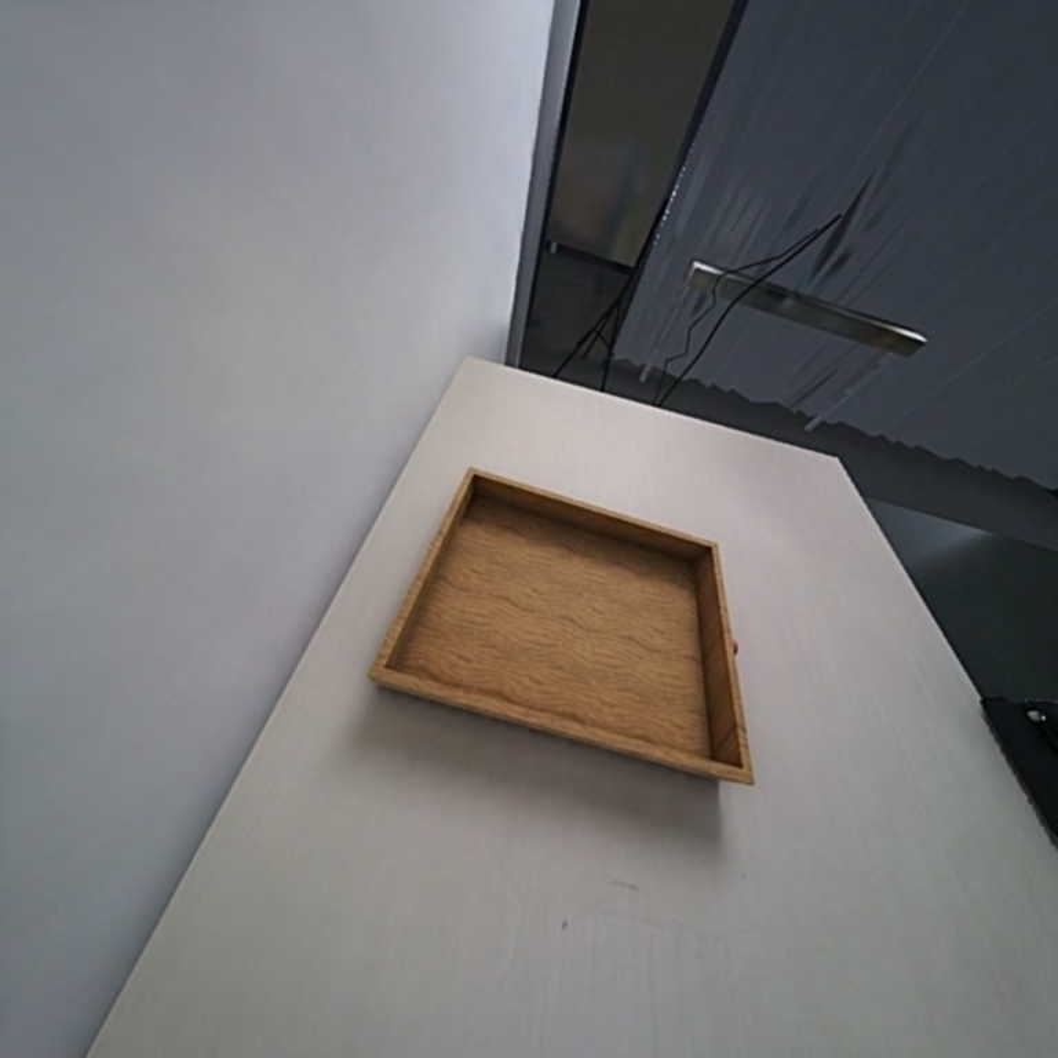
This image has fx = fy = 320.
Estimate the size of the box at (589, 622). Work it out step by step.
Real size ≈ 29.0 cm
Edges: (417, 574), (735, 663)
Size in pixels = sqrt((735 - 417)^2 + (663 - 574)^2) = 330 px
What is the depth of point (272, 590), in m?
0.199
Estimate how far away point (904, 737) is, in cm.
31.3
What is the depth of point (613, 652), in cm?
29.8
